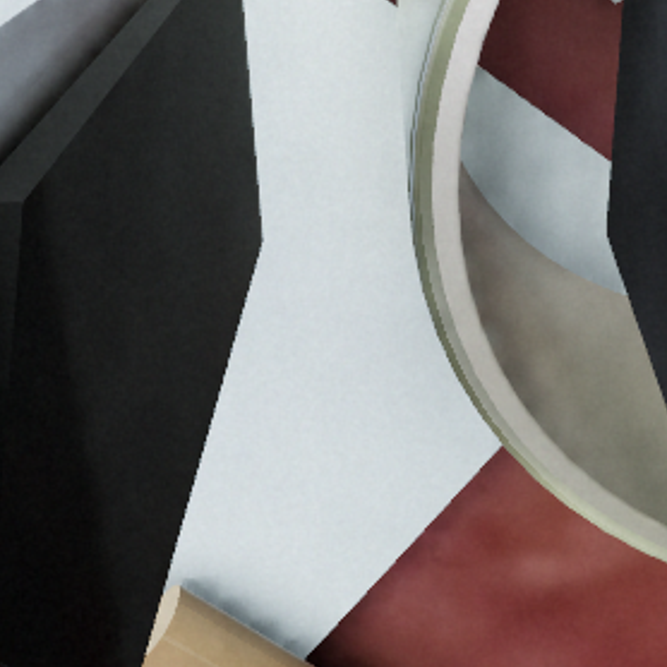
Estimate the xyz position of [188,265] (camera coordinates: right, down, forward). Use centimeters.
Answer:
(-0.9, -0.4, 6.6)

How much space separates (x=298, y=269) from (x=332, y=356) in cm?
1.4

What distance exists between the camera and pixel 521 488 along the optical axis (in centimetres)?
15.5

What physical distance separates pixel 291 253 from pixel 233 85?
0.182 feet

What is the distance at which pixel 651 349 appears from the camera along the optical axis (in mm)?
76

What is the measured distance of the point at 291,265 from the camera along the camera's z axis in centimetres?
13.6

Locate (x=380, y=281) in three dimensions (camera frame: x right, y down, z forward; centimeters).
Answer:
(0.6, -0.7, 13.6)

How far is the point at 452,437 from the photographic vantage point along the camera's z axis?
14.9cm

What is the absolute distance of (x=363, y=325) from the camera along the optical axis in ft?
0.46

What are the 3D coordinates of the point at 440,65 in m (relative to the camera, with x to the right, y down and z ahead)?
(0.007, -0.018, 0.070)

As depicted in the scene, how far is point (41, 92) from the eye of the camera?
47 millimetres

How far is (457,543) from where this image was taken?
16.2 cm

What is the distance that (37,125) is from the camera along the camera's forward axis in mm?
45

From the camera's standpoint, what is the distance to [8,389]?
4.0cm

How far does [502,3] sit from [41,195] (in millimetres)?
89
